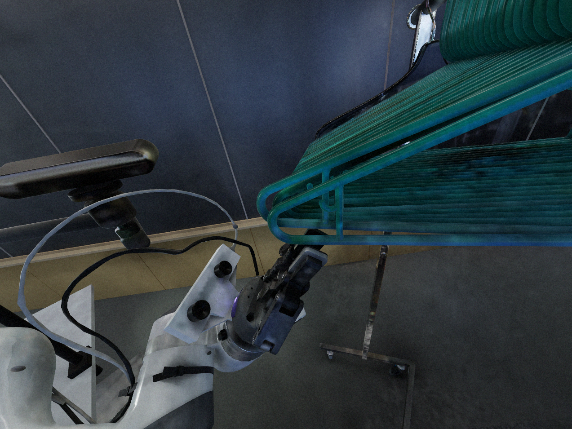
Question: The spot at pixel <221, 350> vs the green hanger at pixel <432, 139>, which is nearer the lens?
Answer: Closer: the green hanger at pixel <432, 139>

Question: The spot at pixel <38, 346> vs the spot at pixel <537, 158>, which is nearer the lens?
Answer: Closer: the spot at pixel <537, 158>

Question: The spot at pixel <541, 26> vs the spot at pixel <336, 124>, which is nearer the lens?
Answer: Closer: the spot at pixel <541, 26>

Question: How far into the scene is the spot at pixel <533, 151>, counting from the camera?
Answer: It's about 241 mm away.

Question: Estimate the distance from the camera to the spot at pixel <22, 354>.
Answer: It's 240 mm away.

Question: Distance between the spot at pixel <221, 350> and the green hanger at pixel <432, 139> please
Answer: Roughly 356 mm.

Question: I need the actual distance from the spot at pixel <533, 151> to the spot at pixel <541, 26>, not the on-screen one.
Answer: Straight line: 194 mm.

